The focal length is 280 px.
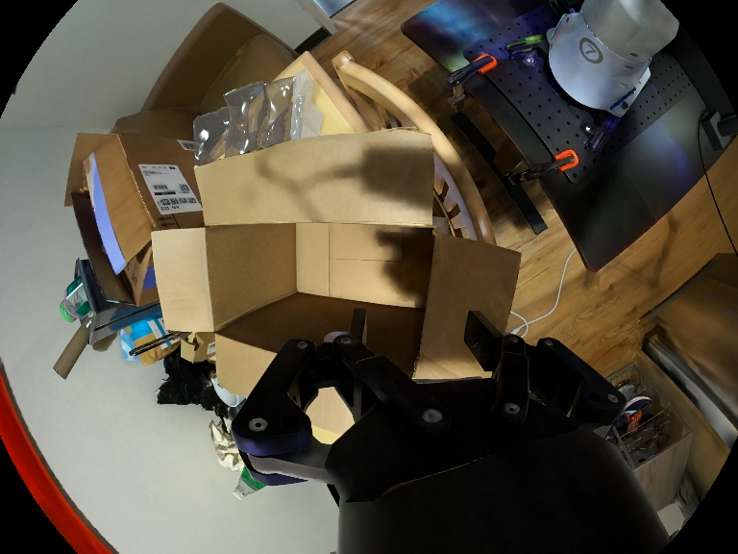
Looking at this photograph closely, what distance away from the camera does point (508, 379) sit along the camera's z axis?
83mm

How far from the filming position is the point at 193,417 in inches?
28.14

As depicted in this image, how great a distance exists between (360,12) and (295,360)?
178.4 centimetres

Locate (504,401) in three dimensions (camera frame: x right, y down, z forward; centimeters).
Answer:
(4.2, 3.8, 7.2)

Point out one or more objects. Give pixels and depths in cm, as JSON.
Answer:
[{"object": "cardboard tube", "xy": [70, 359], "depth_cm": 36.5}]

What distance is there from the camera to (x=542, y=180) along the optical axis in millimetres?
379

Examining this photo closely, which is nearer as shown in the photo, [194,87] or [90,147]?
[90,147]

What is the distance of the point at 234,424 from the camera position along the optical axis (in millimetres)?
64

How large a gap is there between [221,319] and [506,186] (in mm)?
1075

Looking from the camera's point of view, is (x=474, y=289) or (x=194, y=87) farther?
(x=194, y=87)

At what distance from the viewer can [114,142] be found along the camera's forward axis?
0.360m

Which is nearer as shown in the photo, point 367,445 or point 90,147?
point 367,445

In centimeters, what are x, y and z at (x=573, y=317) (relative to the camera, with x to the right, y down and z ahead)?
(98.0, 19.6, 106.7)

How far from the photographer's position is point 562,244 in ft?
3.372

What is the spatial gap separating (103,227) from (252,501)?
95.3cm

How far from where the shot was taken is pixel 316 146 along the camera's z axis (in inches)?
9.64

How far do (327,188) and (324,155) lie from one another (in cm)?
3.3

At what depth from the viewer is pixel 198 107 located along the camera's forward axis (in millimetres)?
985
